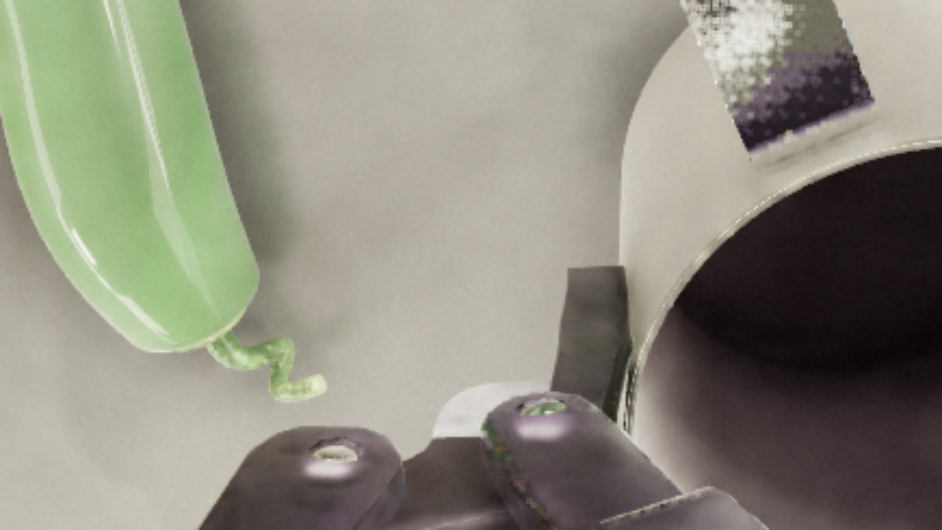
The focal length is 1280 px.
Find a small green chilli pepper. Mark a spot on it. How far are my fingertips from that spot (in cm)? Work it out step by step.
Where the fingertips would meet: at (887, 312), depth ≈ 16.9 cm
Small green chilli pepper: at (154, 187), depth ≈ 19.7 cm
Forward = object depth - fingertip depth = 19.7 - 16.9 = 2.8 cm
Right of the fingertips ≈ -10.7 cm
Down from the fingertips ≈ -1.8 cm
Straight-line distance = sqrt(forward^2 + right^2 + down^2) = sqrt(2.8^2 + (-10.7)^2 + (-1.8)^2) = 11.2 cm
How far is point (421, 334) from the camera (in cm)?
23.5
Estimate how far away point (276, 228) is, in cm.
22.8
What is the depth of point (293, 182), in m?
0.224
